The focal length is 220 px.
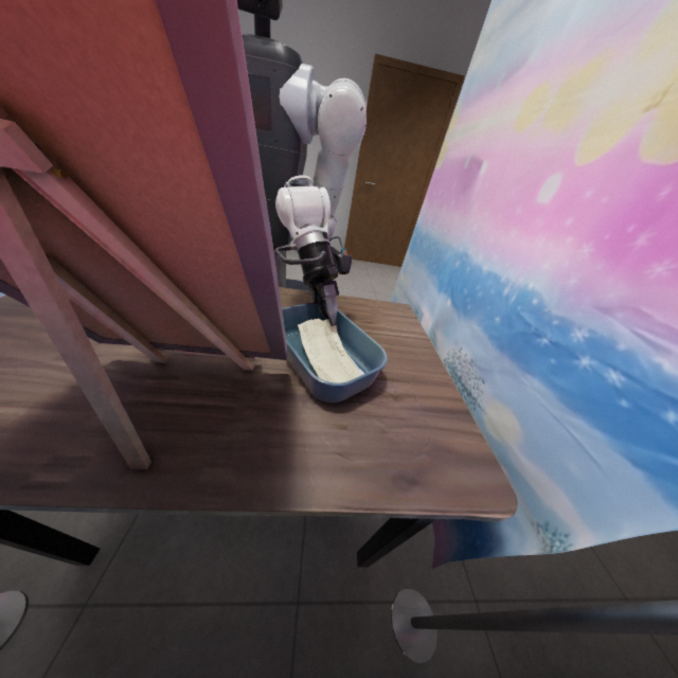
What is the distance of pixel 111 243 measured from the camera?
0.160 metres

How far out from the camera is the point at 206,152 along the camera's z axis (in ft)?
0.382

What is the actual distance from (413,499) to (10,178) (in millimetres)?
459

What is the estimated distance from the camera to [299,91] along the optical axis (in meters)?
0.470

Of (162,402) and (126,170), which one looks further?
(162,402)

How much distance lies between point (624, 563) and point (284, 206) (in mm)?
1791

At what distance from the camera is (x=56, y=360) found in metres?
0.373

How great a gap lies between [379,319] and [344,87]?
0.529 metres

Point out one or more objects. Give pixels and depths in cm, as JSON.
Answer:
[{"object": "wooden easel stand", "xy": [42, 281], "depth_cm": 14.9}]

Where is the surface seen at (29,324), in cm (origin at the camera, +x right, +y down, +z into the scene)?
(-60.8, -2.8, 42.8)

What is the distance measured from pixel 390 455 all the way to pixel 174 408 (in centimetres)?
34.0

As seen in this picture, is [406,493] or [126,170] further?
[406,493]

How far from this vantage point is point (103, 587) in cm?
64.9

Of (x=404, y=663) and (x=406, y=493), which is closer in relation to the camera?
(x=406, y=493)

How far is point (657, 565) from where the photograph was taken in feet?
2.949

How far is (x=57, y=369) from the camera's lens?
36.1 cm

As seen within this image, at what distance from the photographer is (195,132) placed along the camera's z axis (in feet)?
0.362

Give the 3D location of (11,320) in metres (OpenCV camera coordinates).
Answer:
(-0.646, -0.037, 0.429)
